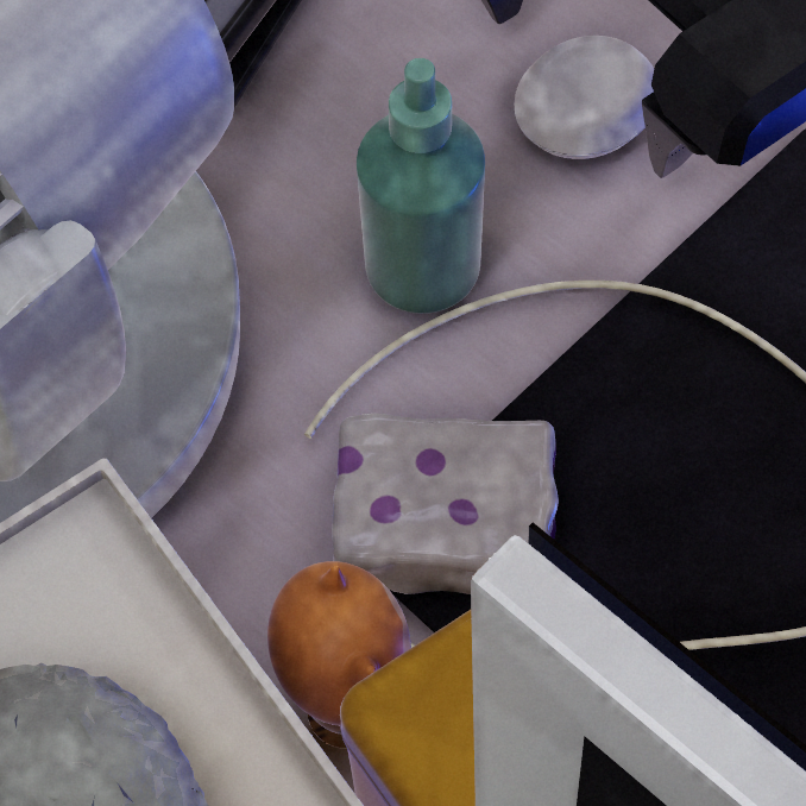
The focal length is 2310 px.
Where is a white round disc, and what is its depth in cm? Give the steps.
Location: (560, 94)
Endpoints: (584, 35), (584, 159)
Apparent size = 159 − 35 = 124 px
True size ≈ 4.8 cm
Distance = focal length × true size ÷ apparent size = 2310 × 4.8 ÷ 124 = 89.4 cm
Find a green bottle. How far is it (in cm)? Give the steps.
Location: (434, 263)
Endpoints: (357, 186), (483, 186)
Apparent size = 483 − 357 = 126 px
True size ≈ 4.3 cm
Distance = focal length × true size ÷ apparent size = 2310 × 4.3 ÷ 126 = 78.8 cm
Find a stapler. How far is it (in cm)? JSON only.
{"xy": [238, 0], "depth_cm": 85.9}
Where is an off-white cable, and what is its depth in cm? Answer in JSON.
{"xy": [356, 376], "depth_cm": 81.5}
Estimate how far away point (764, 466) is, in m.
0.796
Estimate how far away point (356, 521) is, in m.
0.760
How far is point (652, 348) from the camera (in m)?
0.820
